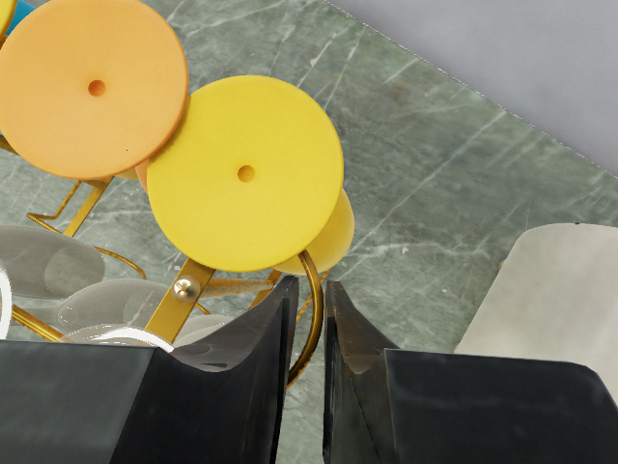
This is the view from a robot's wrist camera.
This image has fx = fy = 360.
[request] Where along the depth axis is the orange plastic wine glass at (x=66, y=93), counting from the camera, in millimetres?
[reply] 145 millimetres
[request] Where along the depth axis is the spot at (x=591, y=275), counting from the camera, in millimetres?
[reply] 282 millimetres
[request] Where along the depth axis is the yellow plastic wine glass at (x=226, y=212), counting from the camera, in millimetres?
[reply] 138 millimetres
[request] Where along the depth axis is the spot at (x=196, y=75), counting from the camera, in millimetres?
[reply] 540 millimetres
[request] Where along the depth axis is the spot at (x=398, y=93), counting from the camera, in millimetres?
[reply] 523 millimetres
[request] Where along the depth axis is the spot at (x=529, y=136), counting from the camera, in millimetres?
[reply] 507 millimetres
